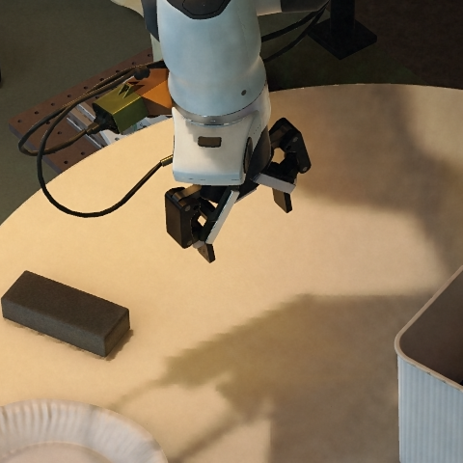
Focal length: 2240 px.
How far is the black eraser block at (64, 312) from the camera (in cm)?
231.2
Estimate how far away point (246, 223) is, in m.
2.375
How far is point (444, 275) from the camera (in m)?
2.305
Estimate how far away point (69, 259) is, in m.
2.345
